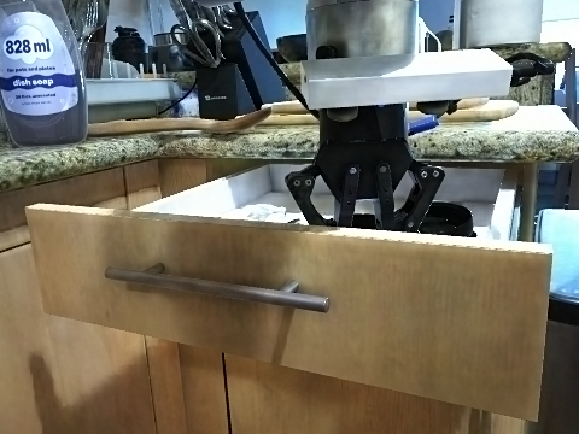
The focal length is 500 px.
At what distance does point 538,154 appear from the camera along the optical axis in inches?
22.19

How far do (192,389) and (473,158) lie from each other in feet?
2.11

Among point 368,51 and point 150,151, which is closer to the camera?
point 368,51

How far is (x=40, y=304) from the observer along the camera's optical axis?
0.64m

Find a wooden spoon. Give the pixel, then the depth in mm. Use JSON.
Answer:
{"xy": [215, 128], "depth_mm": 722}

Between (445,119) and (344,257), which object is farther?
(445,119)

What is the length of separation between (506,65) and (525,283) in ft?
0.46

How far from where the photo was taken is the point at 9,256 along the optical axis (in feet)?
1.95

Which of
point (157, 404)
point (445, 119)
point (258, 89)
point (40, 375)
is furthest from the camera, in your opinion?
point (258, 89)

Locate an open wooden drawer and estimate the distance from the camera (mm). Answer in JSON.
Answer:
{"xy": [465, 336], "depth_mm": 339}

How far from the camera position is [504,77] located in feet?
1.08

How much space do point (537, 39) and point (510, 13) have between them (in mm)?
76

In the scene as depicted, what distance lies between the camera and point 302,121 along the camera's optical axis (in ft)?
2.65

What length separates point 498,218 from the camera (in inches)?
19.27

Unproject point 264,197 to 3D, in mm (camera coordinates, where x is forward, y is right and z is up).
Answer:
(864, -43, 34)

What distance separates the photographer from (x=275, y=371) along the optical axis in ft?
2.72

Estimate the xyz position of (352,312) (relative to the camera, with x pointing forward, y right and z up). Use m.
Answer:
(0.370, 0.046, -0.070)

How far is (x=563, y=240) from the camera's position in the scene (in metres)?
0.83

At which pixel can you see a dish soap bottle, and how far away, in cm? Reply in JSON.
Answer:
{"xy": [53, 80], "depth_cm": 64.7}

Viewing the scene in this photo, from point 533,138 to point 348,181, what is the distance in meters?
0.27
